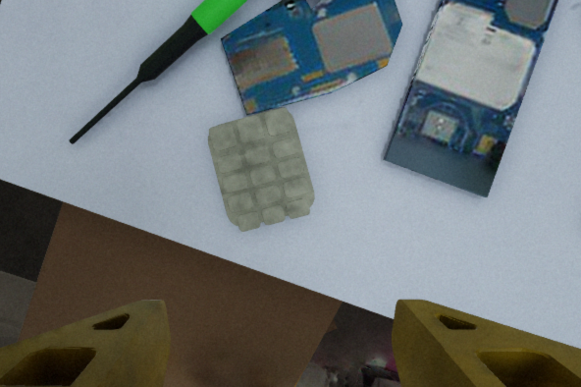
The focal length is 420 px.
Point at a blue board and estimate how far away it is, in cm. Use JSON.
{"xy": [343, 29], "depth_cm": 18.4}
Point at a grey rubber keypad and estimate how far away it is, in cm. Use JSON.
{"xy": [278, 170], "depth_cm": 18.4}
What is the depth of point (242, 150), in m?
0.19
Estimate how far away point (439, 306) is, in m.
0.08
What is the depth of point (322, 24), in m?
0.18
